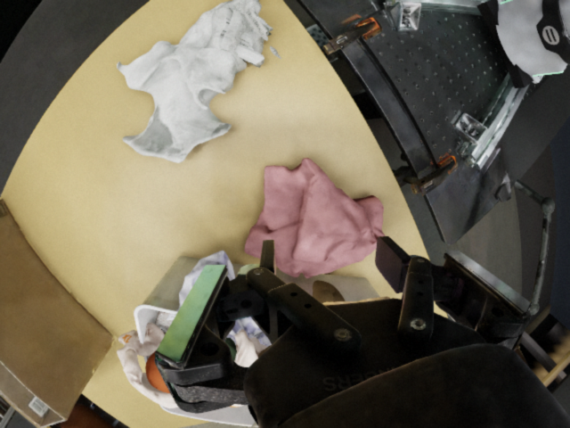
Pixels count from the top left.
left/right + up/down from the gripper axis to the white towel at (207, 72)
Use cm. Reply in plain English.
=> The in-plane displacement from the gripper axis to the white towel at (207, 72) amounts to 12.5 cm left and 16.6 cm up.
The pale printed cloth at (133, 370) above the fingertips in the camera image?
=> No.
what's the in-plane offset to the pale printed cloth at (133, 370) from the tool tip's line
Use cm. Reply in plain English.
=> 21.2 cm left and 18.0 cm down, then it's aligned.
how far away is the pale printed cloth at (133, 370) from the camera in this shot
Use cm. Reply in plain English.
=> 23.5 cm or so.
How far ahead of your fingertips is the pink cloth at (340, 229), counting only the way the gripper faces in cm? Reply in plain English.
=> About 16.0 cm, forward only.
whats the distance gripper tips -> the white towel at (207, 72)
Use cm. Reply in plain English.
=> Something like 28.3 cm.
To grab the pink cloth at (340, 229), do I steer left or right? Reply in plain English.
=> For the pink cloth at (340, 229), it's right.
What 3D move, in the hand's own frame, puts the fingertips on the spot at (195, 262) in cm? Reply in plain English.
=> It's 17.1 cm left, 12.7 cm down and 21.7 cm forward.
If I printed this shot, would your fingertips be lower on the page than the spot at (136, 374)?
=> No.
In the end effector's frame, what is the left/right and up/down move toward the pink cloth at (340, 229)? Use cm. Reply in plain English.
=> The in-plane displacement from the gripper axis to the pink cloth at (340, 229) amounts to 5.3 cm right and 4.8 cm down.
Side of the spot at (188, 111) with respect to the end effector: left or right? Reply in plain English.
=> Left!
